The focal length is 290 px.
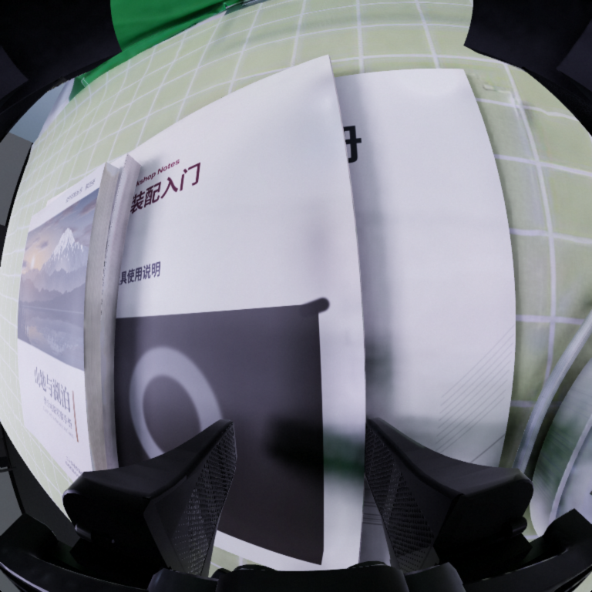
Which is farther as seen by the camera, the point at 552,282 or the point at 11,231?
the point at 11,231

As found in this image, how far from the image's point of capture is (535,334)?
3.73 inches

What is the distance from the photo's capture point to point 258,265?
127mm

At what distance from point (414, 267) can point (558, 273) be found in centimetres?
7.3

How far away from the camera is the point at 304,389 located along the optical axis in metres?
0.112

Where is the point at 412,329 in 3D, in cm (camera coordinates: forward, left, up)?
(11.1, -4.8, -1.4)

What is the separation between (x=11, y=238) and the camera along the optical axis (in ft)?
1.134

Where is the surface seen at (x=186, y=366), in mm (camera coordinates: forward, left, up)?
(140, 57, -37)

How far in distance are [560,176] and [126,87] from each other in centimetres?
41.2

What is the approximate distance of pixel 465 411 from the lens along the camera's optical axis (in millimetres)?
99

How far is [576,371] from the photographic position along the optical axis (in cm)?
8.4

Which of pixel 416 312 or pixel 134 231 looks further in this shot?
pixel 134 231

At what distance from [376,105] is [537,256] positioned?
0.362 feet

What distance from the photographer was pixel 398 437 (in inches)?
3.28

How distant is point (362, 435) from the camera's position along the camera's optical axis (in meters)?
0.101

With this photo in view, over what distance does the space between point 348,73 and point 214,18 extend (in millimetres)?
219
